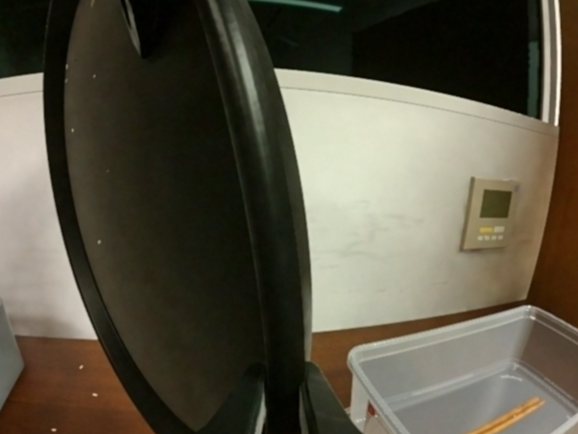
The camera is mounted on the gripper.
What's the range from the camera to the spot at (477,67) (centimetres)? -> Estimated at 54.9cm.
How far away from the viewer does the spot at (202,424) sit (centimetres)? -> About 18.9cm.
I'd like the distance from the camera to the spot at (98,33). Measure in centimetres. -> Around 17.1cm.
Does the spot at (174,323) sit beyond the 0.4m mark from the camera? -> No.
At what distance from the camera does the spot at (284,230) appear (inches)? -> I'd estimate 2.5in.
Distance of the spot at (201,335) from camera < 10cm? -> No.
